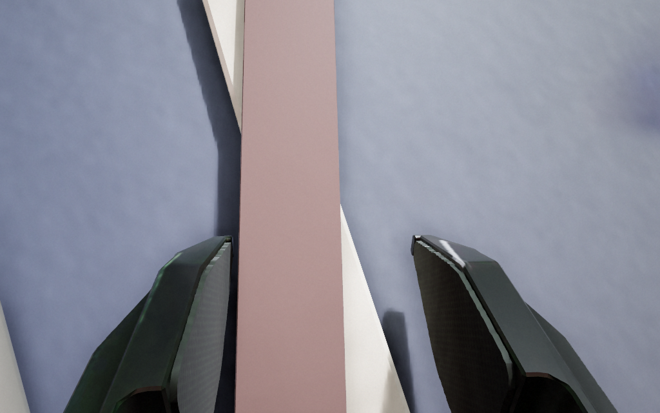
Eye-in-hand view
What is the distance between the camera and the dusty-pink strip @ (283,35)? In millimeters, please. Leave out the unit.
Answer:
115
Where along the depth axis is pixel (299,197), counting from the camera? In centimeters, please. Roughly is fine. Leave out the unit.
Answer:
10
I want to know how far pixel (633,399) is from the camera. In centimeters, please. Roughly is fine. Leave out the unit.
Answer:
12
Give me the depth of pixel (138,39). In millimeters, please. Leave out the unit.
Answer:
132
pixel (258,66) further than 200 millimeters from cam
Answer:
No.
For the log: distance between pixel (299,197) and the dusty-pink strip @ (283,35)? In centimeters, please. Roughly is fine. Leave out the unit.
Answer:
5
